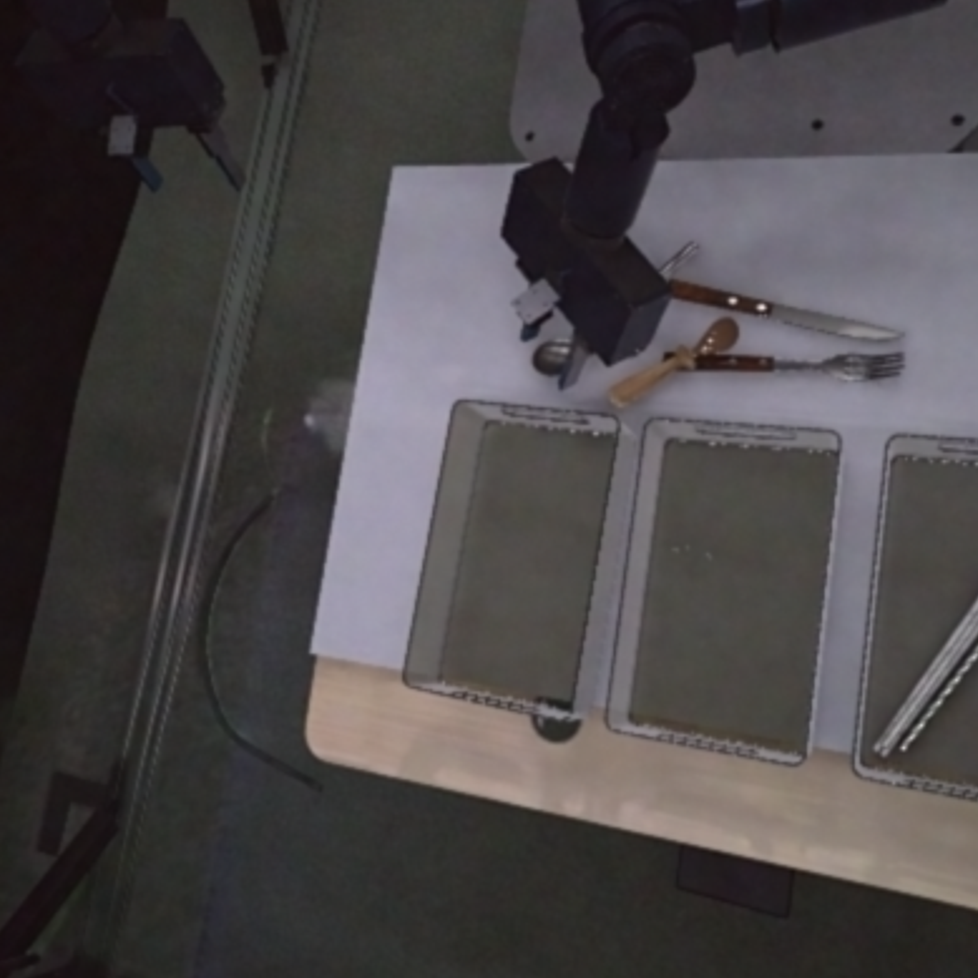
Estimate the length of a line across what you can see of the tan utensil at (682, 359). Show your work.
Actual span ≈ 12.7 cm
Opposite edges: (613, 403), (739, 325)
Span in pixels = sqrt((739 - 613)^2 + (403 - 325)^2) = 148 px
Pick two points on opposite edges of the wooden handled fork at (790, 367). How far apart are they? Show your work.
Actual span ≈ 18.9 cm
Opposite edges: (674, 369), (905, 366)
Span in pixels = sqrt((905 - 674)^2 + (369 - 366)^2) = 231 px
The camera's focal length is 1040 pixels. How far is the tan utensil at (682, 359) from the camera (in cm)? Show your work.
Distance from the camera = focal length * actual span / span in pixels = 1040 * 12.7 / 148 = 89.2 cm
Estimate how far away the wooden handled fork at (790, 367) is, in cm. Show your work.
Distance from the camera = focal length * actual span / span in pixels = 1040 * 18.9 / 231 = 85.1 cm
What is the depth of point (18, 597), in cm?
187.6
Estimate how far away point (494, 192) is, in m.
1.037
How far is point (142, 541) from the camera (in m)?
1.874
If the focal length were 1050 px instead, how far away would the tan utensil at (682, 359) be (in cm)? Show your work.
Distance from the camera = focal length * actual span / span in pixels = 1050 * 12.7 / 148 = 90.1 cm
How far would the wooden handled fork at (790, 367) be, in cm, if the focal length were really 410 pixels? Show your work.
Distance from the camera = focal length * actual span / span in pixels = 410 * 18.9 / 231 = 33.5 cm
